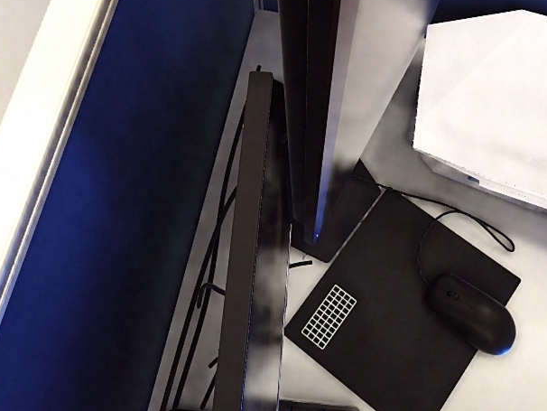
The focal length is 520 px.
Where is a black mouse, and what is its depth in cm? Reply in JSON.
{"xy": [490, 331], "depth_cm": 62.7}
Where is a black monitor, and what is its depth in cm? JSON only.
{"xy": [252, 332], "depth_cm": 21.8}
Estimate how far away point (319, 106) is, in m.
0.275
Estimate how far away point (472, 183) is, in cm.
71.8
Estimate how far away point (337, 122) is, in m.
0.328
